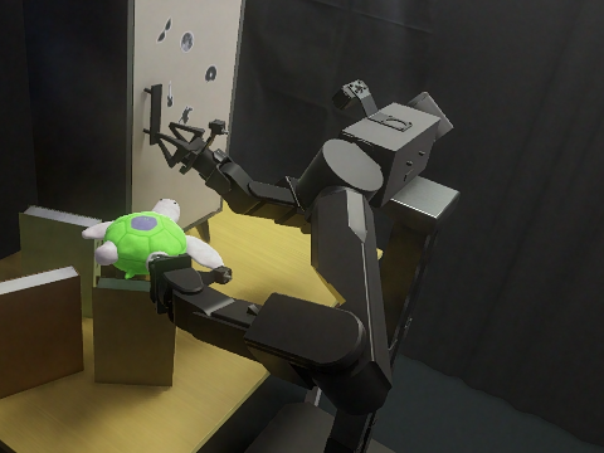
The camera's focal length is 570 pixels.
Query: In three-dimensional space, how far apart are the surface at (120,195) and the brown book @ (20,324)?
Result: 0.4 metres.
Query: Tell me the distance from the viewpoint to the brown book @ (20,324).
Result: 1.1 metres.
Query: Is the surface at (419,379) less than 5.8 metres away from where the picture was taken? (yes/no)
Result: Yes.
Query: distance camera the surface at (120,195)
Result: 1.3 metres.
